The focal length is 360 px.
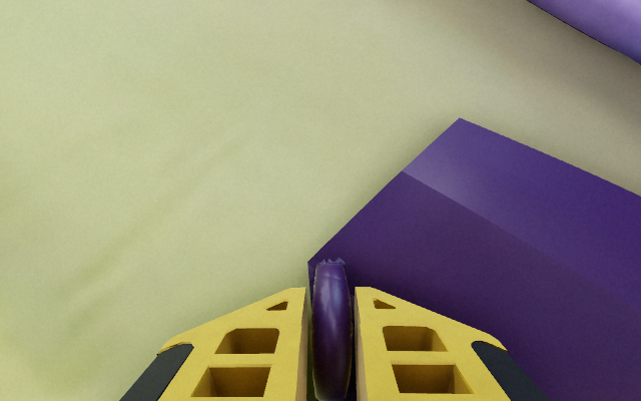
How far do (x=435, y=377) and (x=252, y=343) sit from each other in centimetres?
3.7

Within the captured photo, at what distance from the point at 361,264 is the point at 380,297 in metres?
0.01

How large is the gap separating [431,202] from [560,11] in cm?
8.4

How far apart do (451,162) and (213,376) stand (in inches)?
3.03

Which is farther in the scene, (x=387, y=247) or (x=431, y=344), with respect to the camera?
(x=387, y=247)

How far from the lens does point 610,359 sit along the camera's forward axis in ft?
0.28

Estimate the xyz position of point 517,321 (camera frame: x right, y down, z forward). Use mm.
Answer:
(50, 31, 90)

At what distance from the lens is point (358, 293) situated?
0.09 meters

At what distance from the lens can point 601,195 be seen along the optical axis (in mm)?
95

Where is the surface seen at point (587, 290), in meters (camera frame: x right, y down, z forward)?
(0.066, 0.022, 0.088)

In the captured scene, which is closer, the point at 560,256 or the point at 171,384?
the point at 171,384

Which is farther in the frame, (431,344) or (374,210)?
(374,210)

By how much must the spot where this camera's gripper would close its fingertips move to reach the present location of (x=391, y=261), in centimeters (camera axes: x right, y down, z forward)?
(1.6, -1.0, 0.0)

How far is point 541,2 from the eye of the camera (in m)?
0.12

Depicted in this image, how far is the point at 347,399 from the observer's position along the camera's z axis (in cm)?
9.1

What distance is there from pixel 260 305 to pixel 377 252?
35mm

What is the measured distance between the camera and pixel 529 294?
0.295 ft

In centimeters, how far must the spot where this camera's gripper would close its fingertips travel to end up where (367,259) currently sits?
1.4

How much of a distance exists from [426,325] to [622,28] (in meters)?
0.12

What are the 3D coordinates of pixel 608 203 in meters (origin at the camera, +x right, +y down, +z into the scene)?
(0.076, 0.001, 0.094)

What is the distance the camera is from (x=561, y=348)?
0.09m

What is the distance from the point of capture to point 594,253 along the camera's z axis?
0.09 m

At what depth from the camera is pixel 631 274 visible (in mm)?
88

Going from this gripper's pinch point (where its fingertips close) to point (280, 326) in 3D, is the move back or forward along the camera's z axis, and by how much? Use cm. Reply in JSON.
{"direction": "back", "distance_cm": 2.4}

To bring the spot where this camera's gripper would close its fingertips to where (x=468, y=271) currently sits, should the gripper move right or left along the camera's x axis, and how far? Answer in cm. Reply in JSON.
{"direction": "right", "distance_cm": 3.6}
